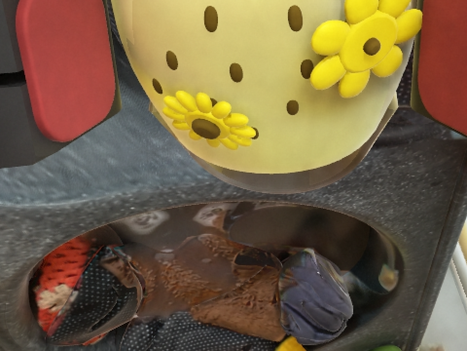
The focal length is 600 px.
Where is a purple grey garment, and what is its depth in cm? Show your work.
Pixel: (307, 292)
Edges: (280, 308), (345, 284)
Span in the image = sqrt((345 - 280)^2 + (308 - 284)^2) = 69 px
True span: about 9.8 cm
Distance from the camera = focal length * true span / span in the image = 600 * 9.8 / 69 = 85.2 cm
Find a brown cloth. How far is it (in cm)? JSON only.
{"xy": [240, 278], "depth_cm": 82.9}
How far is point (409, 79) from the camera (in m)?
0.48
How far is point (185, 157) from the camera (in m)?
0.53
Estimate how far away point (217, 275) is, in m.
0.82
